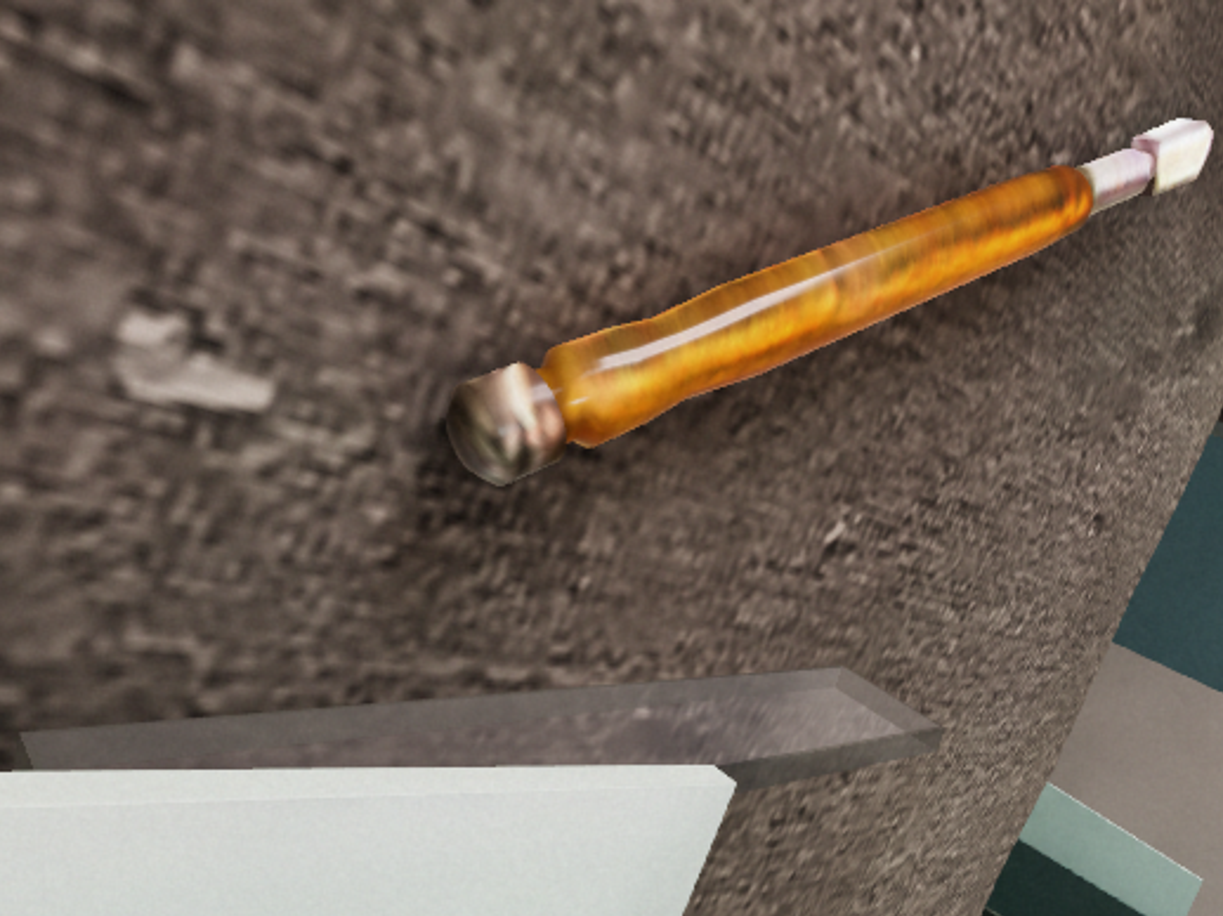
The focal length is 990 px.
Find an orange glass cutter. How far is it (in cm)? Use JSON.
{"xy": [768, 303], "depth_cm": 13.8}
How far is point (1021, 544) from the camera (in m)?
0.244
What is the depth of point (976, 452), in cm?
21.4
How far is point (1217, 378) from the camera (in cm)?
29.3
